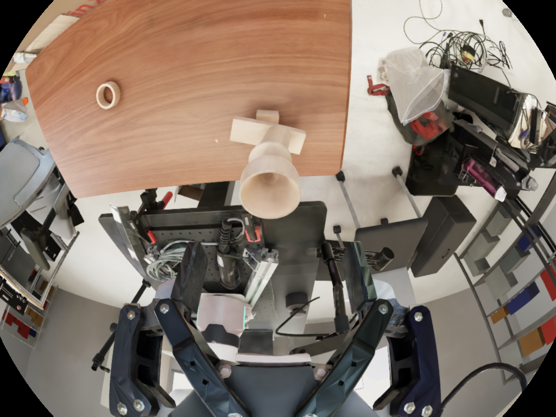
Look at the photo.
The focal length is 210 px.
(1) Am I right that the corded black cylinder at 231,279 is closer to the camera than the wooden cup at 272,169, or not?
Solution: no
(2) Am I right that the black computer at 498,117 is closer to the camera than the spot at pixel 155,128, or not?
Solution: no
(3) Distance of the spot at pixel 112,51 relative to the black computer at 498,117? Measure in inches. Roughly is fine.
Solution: 51 inches
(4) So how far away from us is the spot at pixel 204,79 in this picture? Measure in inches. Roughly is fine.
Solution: 9 inches
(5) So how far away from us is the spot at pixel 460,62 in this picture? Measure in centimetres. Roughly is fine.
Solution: 67 centimetres
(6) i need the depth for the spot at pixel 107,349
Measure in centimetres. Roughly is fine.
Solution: 33 centimetres
